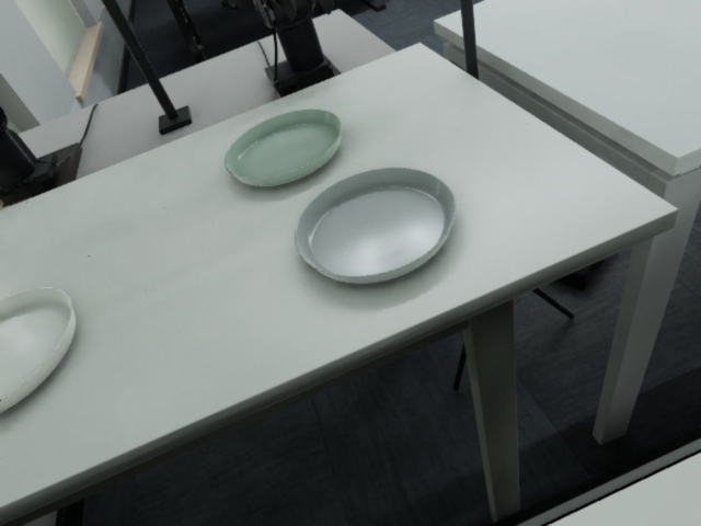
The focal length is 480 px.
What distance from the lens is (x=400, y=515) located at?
3.351 ft

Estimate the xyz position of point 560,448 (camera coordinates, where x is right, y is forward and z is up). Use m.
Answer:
(0.453, 1.034, -0.401)

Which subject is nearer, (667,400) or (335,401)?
(667,400)

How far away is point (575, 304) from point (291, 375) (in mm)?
1063

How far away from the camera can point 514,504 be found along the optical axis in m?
0.885

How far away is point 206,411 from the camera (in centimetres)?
43.6

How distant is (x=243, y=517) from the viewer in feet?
3.618

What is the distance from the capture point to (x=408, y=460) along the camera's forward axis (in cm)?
109.9

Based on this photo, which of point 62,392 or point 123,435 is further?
point 62,392

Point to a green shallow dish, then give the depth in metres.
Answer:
(255,155), 0.747 metres

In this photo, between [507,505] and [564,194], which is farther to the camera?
[507,505]

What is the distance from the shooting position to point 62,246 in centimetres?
70.9

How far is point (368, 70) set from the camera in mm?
872

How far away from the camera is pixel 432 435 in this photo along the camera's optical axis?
3.694 ft

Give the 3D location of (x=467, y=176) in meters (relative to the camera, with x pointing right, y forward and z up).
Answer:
(0.141, 0.580, 0.104)

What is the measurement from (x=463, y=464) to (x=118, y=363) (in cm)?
81.9

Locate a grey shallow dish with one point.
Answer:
(386,237)

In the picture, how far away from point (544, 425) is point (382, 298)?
31.28 inches

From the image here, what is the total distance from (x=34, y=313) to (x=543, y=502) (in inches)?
35.84
